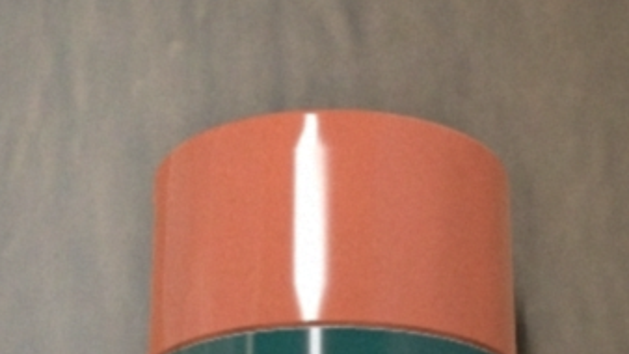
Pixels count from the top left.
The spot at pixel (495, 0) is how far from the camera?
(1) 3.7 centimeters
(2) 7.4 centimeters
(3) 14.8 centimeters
3
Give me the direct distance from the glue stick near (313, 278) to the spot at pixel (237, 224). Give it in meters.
0.007 meters
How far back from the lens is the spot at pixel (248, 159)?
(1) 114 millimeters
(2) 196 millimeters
1
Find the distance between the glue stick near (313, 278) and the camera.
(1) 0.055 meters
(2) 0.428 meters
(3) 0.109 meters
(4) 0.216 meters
3
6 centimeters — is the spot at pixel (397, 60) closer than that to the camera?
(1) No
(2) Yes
1
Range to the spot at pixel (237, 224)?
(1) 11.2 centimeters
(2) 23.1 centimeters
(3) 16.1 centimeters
1
